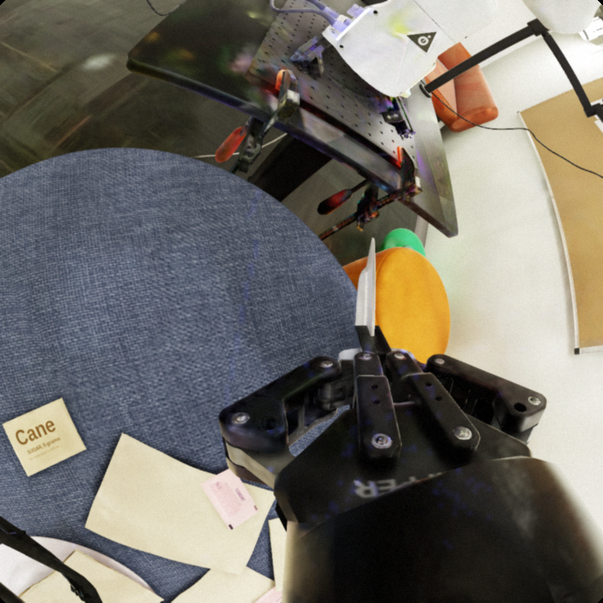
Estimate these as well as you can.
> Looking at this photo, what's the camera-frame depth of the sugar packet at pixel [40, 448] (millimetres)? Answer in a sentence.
That's 144 mm.
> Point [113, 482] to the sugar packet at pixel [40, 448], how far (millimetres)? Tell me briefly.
~68 mm
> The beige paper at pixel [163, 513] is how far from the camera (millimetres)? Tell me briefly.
Depth: 190 mm.
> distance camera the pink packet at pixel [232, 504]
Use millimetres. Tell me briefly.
Somewhere near 223 mm.
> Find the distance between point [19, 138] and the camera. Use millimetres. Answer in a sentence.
Point [19, 138] sits about 593 mm away.
